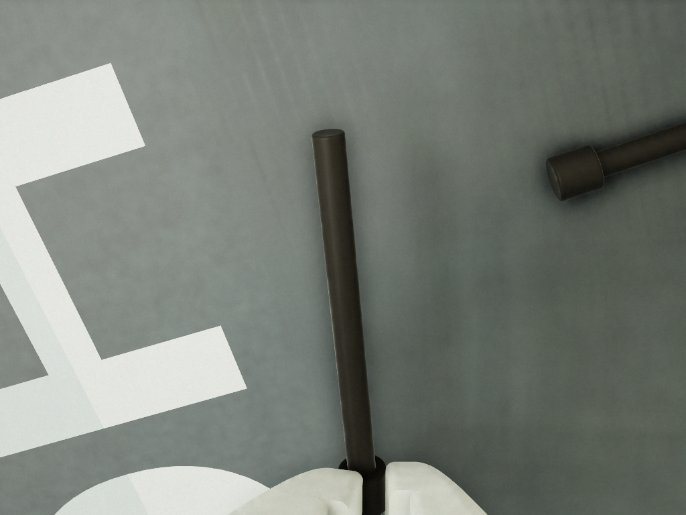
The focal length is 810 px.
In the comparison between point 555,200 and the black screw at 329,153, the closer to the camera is the black screw at 329,153.
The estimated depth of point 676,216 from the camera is 9.6 centimetres.
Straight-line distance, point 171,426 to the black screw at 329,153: 5.2 centimetres.
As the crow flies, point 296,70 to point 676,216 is 4.8 centimetres.
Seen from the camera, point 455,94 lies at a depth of 9.0 centimetres.
